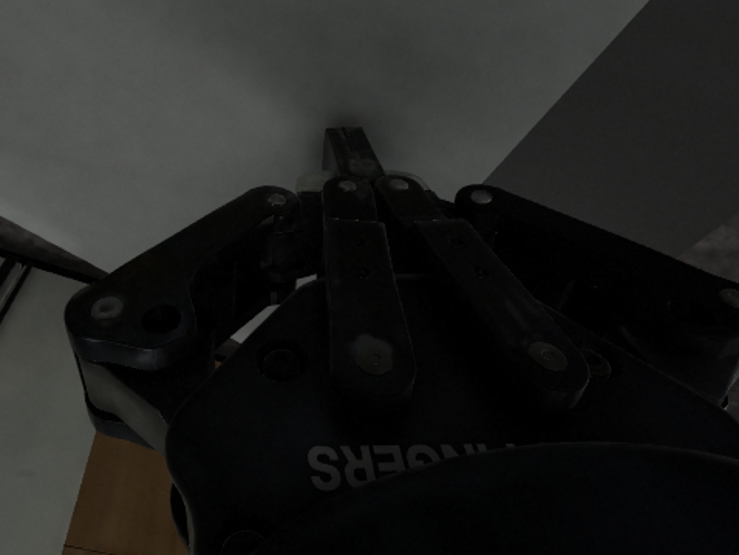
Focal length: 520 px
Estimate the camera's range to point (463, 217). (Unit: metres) 0.128 m
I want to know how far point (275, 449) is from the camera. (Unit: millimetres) 73 mm
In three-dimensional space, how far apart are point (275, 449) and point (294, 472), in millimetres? 4 mm
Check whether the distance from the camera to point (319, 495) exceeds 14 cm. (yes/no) no
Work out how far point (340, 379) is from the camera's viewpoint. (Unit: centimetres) 7.6 cm
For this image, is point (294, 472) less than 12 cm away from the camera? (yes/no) yes
